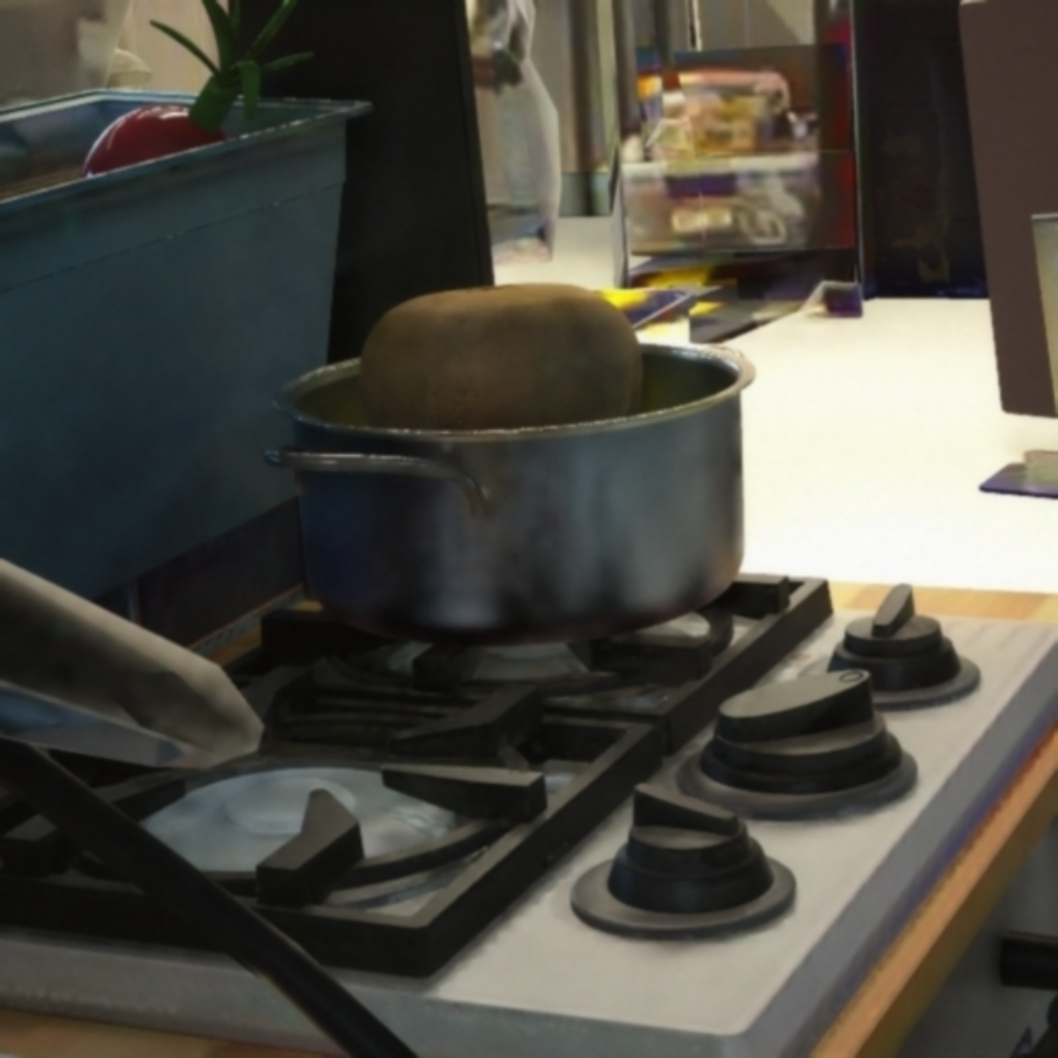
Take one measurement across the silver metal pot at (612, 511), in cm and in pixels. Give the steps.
Real span ≈ 12.1 cm
Opposite edges: (299, 513), (743, 479)
Span in the image = √((743 - 299)² + (513 - 479)²) = 445 px
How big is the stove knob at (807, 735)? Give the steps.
Real span ≈ 4.6 cm
Opposite edges: (700, 753), (886, 723)
Span in the image = √((886 - 700)² + (753 - 723)²) = 188 px
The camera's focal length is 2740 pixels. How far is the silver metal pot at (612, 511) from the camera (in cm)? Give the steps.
Distance = focal length · real span / span in the image = 2740 · 12.1 / 445 = 74.5 cm
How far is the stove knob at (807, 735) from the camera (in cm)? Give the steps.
Distance = focal length · real span / span in the image = 2740 · 4.6 / 188 = 67.0 cm
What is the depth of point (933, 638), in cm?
73.7
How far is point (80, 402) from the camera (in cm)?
73.0
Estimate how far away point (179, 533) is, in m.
0.793
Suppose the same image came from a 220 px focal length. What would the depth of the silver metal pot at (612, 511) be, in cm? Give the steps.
Distance = focal length · real span / span in the image = 220 · 12.1 / 445 = 6.0 cm
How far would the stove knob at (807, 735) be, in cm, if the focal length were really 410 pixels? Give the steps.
Distance = focal length · real span / span in the image = 410 · 4.6 / 188 = 10.0 cm
